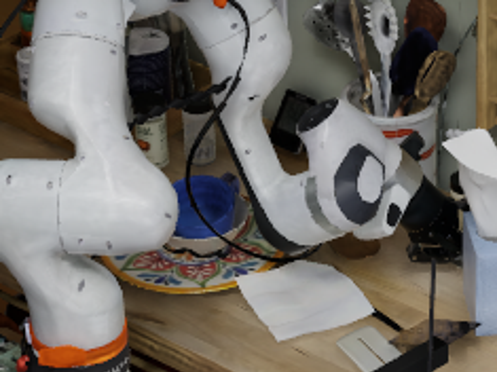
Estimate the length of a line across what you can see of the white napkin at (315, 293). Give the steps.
Physical size: about 14.2 cm
Endpoints: (255, 310), (354, 283)
Size in the image = sqrt((354 - 255)^2 + (310 - 283)^2) = 103 px
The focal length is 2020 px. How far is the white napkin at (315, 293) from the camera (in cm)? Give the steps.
Depth = focal length * physical size / size in the image = 2020 * 14.2 / 103 = 278.5 cm
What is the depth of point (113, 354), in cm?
245.0
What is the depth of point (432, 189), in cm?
278.2
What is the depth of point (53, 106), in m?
2.351
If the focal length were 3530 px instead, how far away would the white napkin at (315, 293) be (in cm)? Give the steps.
Depth = focal length * physical size / size in the image = 3530 * 14.2 / 103 = 486.7 cm
